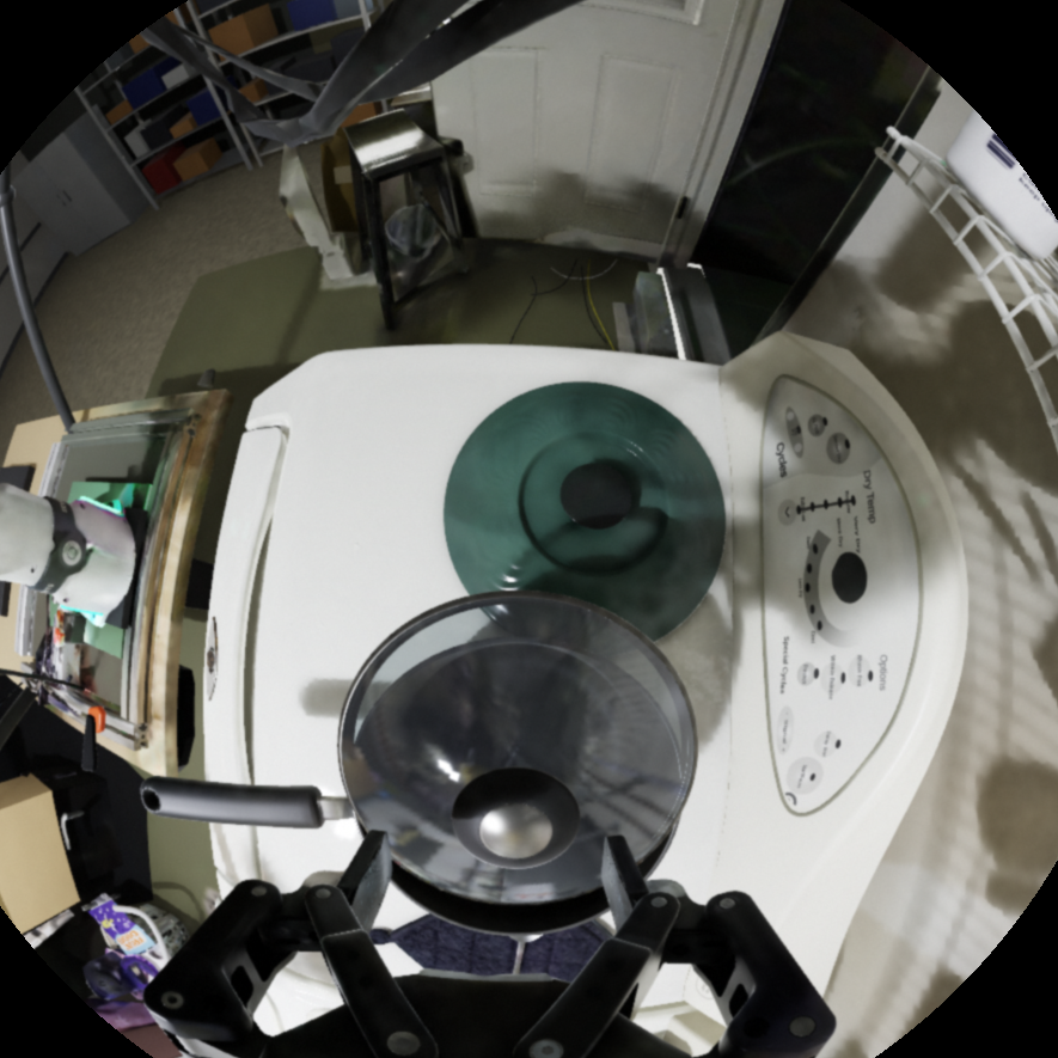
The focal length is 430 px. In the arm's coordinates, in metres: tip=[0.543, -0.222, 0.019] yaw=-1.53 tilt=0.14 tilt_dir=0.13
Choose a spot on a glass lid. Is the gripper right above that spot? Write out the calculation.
Glass lid: pixel (583, 709)
Spot straight below the gripper: (497, 835)
Error right in the picture ~ 0.038 m
Error up in the picture ~ 0.048 m
Picture right, in the arm's axes = (cos(yaw), sin(yaw)) = (cos(-1.53), sin(-1.53)) = (0.041, -0.999)
Picture up, in the arm's axes = (-sin(yaw), cos(yaw)) = (0.999, 0.041)
Move = error right * picture right + error up * picture up = 0.038 * (0.041, -0.999) + 0.048 * (0.999, 0.041) = (0.050, -0.036) m
Target = tip + move = (0.543, -0.222) + (0.050, -0.036) = (0.593, -0.258) m
Length of the move = sqrt(0.050**2 + (-0.036)**2) = 0.062 m
Lined up (within 0.02 m)? 0.062 >= 0.02, so no
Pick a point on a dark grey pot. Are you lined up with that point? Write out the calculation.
Dark grey pot: pixel (187, 806)
Spot straight below the gripper: (497, 835)
Error right in the picture ~ -0.197 m
Error up in the picture ~ -0.038 m (measured parallel to the ground, though from here the point appears above the landing spot)
Picture right, in the arm's axes = (cos(yaw), sin(yaw)) = (cos(-1.53), sin(-1.53)) = (0.041, -0.999)
Picture up, in the arm's axes = (-sin(yaw), cos(yaw)) = (0.999, 0.041)
Move = error right * picture right + error up * picture up = -0.197 * (0.041, -0.999) + (-0.038) * (0.999, 0.041) = (-0.046, 0.195) m
Target = tip + move = (0.543, -0.222) + (-0.046, 0.195) = (0.497, -0.027) m
Length of the move = sqrt((-0.046)**2 + 0.195**2) = 0.200 m
Lined up (within 0.02 m)? 0.200 >= 0.02, so no
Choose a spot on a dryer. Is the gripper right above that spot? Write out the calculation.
Dryer: pixel (221, 676)
Spot straight below the gripper: (497, 835)
Error right in the picture ~ -0.297 m
Error up in the picture ~ 0.028 m
Picture right, in the arm's axes = (cos(yaw), sin(yaw)) = (cos(-1.53), sin(-1.53)) = (0.041, -0.999)
Picture up, in the arm's axes = (-sin(yaw), cos(yaw)) = (0.999, 0.041)
Move = error right * picture right + error up * picture up = -0.297 * (0.041, -0.999) + 0.028 * (0.999, 0.041) = (0.016, 0.298) m
Target = tip + move = (0.543, -0.222) + (0.016, 0.298) = (0.559, 0.076) m
Length of the move = sqrt(0.016**2 + 0.298**2) = 0.298 m
Lined up (within 0.02 m)? 0.298 >= 0.02, so no
